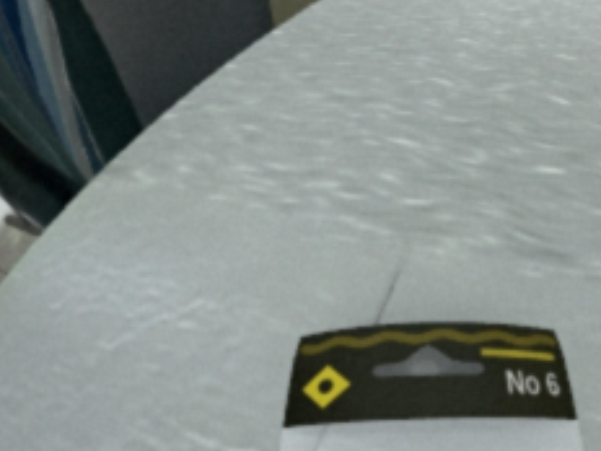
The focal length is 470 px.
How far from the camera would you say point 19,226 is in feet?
5.259

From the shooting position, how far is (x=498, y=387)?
0.303ft

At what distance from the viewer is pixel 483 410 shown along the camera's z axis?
0.089 m

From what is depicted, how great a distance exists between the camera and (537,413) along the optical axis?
8.7 centimetres

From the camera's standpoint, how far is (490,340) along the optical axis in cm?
10.2

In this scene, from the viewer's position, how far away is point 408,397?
9.5cm

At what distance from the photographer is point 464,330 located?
0.344 ft

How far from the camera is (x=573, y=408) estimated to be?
8.7cm

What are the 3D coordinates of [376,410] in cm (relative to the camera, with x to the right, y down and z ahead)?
(1.5, 4.0, 9.5)

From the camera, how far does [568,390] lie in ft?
0.299
